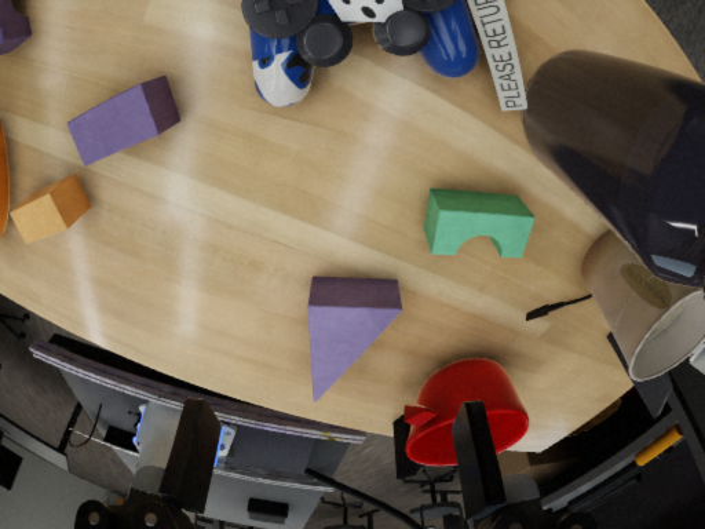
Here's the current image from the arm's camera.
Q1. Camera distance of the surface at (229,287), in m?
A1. 0.314m

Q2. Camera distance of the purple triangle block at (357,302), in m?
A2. 0.280m

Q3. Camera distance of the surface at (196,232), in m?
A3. 0.278m

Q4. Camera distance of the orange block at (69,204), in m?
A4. 0.229m

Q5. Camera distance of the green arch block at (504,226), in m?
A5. 0.232m

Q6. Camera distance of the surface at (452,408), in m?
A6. 0.315m

